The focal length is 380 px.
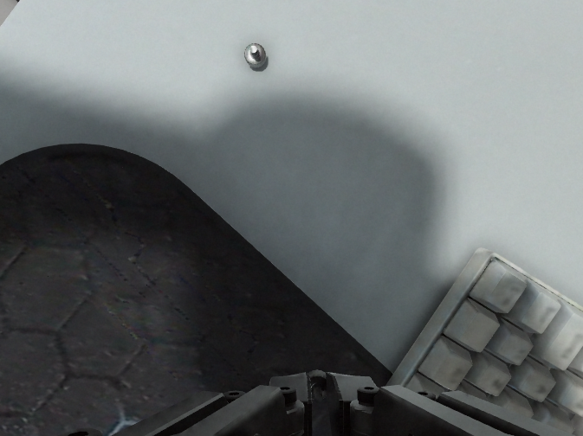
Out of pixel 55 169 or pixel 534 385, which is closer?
pixel 534 385

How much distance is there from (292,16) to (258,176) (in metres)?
0.085

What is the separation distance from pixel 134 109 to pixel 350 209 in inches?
5.02

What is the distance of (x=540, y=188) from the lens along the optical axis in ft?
0.691

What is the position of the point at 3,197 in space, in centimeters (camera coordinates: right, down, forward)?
(-15.3, -1.1, 20.9)

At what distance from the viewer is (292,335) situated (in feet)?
0.713

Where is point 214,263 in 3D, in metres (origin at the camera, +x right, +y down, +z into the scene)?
(-0.042, 0.025, 0.213)

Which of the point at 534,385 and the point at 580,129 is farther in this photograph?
the point at 580,129

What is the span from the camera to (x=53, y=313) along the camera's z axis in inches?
8.50

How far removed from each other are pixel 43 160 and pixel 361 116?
171mm

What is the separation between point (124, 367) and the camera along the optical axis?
219 mm

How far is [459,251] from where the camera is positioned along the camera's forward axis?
21.5cm

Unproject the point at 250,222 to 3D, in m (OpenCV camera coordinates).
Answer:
(-0.022, 0.003, 0.213)

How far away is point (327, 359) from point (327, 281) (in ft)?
0.148

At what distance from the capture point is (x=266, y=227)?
213 mm

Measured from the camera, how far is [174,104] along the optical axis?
206 mm

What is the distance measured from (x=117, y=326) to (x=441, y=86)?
22.1 centimetres

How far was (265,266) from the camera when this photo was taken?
21.3 cm

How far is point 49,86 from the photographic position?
0.205 meters

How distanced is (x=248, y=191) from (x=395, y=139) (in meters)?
0.085
